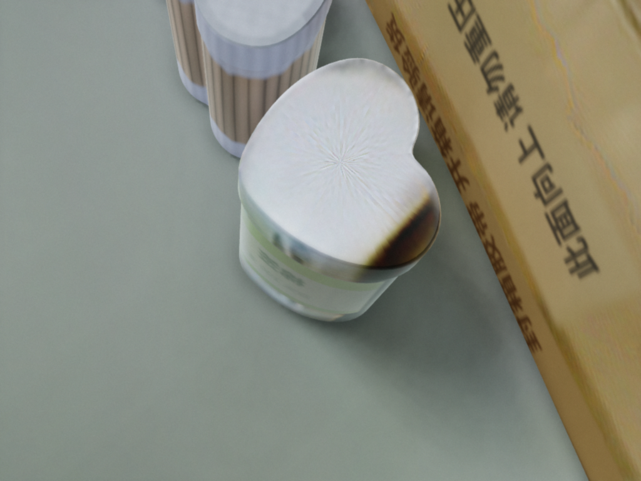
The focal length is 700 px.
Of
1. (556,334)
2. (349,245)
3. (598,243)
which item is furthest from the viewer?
(556,334)

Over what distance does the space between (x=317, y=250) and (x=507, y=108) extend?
81 mm

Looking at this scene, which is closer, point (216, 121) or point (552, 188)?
point (552, 188)

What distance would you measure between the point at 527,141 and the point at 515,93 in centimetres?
1.4

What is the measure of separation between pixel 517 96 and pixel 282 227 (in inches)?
3.23

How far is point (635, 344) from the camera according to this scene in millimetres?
181

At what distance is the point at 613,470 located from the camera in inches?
8.26

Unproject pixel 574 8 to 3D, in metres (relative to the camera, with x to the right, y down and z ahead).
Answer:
(0.059, -0.054, 0.164)

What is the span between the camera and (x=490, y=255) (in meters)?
0.24

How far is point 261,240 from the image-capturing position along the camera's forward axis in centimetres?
18.5

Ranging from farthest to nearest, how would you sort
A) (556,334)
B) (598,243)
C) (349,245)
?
(556,334), (598,243), (349,245)

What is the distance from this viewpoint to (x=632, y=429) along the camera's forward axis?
0.19m

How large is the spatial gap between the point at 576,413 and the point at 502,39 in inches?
4.58

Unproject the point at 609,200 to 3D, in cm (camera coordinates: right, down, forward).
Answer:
(7.1, -1.0, 17.3)

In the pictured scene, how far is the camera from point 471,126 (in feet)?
0.74

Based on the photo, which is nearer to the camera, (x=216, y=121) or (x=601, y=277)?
(x=601, y=277)

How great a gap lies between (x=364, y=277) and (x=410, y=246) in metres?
0.01

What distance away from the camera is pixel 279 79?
195 millimetres

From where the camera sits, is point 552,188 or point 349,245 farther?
point 552,188

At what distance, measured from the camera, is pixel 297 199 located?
0.16m

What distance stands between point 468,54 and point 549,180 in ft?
0.16

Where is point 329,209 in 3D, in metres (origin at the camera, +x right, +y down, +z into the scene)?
(0.002, -0.007, 0.164)

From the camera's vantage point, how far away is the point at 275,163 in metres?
0.17
